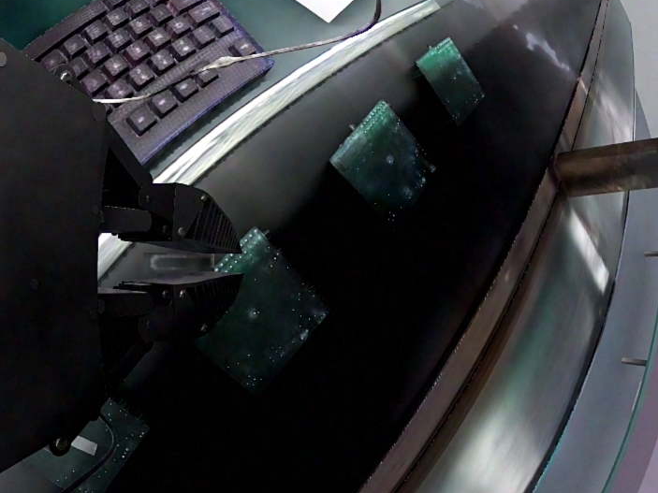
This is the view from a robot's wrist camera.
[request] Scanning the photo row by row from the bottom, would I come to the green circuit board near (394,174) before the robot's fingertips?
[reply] no
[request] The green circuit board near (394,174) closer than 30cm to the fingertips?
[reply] yes
